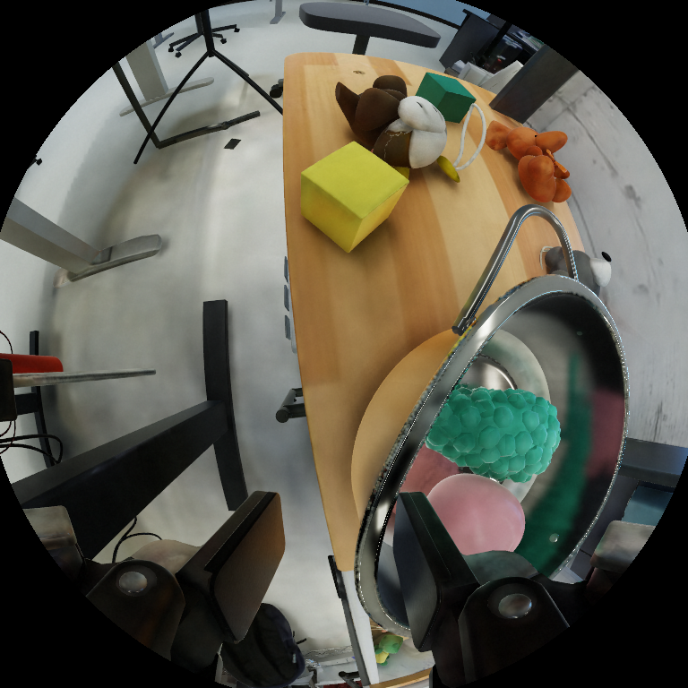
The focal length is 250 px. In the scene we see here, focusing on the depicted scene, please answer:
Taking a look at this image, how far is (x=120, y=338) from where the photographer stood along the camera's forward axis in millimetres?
569

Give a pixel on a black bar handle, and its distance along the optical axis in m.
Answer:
[283, 414], 0.234 m

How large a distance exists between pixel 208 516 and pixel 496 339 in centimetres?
88.2

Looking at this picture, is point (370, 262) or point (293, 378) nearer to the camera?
point (370, 262)

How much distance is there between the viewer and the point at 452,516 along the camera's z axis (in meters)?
0.067

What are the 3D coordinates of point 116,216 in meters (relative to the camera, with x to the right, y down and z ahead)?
(-0.871, -0.488, 0.575)

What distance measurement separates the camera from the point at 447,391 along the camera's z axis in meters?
0.039

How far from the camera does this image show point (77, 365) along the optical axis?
52.4 cm

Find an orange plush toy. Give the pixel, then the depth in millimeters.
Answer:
(541, 168), 95 millimeters

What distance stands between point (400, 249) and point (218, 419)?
56.8 centimetres

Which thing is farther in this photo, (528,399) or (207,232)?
(207,232)

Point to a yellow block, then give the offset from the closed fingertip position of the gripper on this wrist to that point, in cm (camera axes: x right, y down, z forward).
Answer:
(348,211), offset (0.4, -9.2, 1.9)

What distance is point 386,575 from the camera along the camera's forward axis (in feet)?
0.186

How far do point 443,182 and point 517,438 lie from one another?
5.35 inches

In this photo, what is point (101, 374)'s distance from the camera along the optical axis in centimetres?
9.1

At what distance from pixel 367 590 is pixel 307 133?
0.617 feet

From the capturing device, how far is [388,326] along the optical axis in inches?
4.09

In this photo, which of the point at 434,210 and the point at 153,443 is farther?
the point at 153,443

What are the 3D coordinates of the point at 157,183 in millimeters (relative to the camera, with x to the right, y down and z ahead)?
(-702, -604, 610)

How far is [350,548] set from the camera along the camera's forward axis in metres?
0.094
